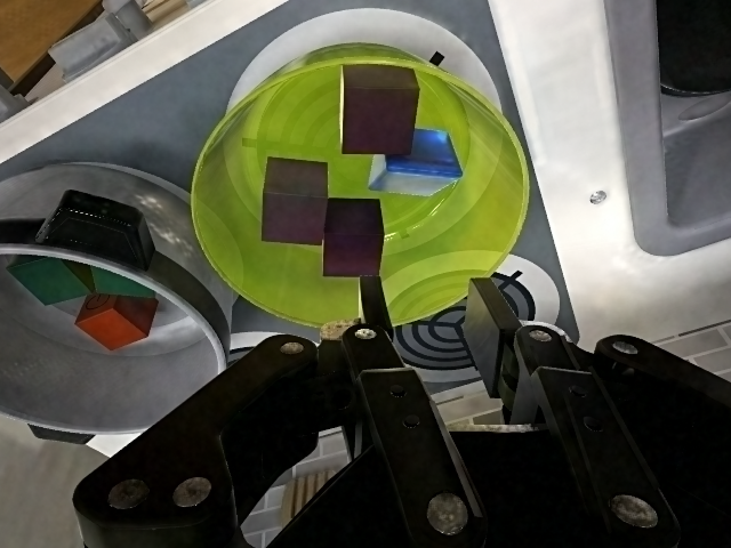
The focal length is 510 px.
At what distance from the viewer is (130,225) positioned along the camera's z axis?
0.167 metres

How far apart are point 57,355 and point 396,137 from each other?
21.2 centimetres

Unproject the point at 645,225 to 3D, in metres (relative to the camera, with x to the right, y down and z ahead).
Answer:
(0.136, -0.024, 0.254)

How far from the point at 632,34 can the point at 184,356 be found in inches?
9.79

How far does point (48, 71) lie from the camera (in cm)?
36.2

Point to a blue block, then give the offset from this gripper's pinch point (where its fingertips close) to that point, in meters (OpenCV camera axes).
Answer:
(415, 176), offset (0.000, -0.046, 0.019)

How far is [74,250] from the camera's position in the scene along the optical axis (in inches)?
6.73

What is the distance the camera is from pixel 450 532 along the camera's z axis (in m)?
0.067

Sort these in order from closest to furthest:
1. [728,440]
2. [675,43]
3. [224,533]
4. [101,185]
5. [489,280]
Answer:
[224,533], [728,440], [489,280], [101,185], [675,43]

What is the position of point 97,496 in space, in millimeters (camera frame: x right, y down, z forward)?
(-40, 33, 75)

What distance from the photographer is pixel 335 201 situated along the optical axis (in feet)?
0.744

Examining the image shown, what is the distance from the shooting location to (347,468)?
91mm

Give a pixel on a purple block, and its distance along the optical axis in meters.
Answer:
(298, 209), 0.201 meters

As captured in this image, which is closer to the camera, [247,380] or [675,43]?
[247,380]

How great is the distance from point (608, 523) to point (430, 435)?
0.089 feet

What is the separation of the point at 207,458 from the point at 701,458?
0.096 m

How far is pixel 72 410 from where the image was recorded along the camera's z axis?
0.252 m

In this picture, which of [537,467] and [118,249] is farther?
[118,249]

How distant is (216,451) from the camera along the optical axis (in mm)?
84
